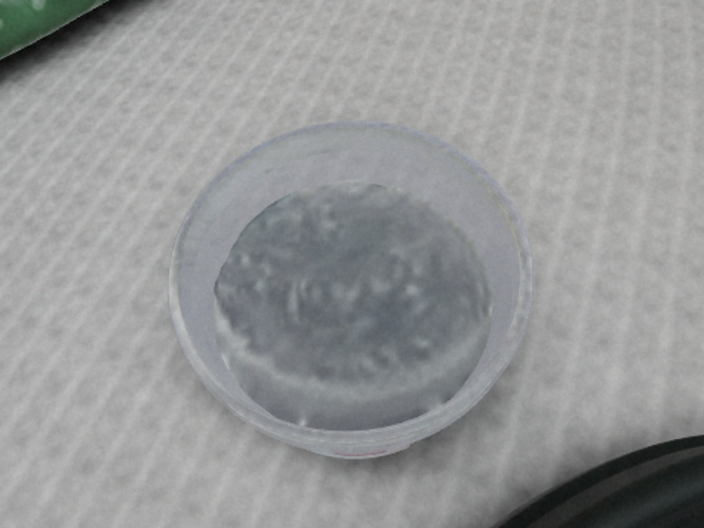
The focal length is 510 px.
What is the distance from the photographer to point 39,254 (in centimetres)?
12.7

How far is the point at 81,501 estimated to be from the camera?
0.322ft

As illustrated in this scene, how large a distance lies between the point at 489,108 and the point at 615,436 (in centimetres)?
8.8

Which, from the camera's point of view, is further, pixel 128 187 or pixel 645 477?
pixel 128 187

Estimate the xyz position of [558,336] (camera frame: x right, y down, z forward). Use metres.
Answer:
(0.044, 0.015, 0.111)

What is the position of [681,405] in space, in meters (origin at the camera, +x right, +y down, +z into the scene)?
(0.064, 0.028, 0.103)

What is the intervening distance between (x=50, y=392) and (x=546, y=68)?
6.08 inches

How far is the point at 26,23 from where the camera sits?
0.491 feet

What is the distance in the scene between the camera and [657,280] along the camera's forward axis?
0.382 feet

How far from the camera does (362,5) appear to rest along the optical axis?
167 mm

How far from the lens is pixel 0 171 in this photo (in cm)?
14.1

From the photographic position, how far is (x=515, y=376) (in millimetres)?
107

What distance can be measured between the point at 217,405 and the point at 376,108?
0.299 feet

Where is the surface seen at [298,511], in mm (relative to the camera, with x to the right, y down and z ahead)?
(-10, 47, 96)

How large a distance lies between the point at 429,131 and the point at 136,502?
0.113 meters

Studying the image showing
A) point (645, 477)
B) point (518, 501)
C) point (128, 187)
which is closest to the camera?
point (645, 477)

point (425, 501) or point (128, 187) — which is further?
point (128, 187)

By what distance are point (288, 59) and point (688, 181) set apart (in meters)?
0.114

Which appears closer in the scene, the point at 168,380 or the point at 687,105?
the point at 168,380

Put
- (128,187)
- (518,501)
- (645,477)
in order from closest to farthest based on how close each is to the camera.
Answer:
(645,477) < (518,501) < (128,187)

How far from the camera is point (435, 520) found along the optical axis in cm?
9.5

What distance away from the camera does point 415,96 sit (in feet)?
0.481
